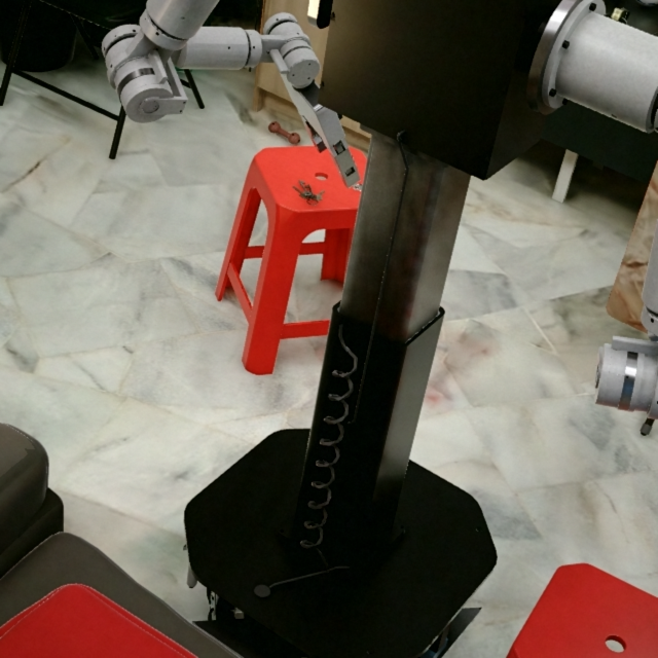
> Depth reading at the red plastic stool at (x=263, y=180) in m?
around 3.04 metres
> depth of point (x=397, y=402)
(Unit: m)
around 2.12 metres
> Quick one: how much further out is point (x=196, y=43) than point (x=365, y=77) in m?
around 0.44 metres
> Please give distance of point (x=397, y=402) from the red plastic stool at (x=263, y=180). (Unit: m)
around 1.06 metres
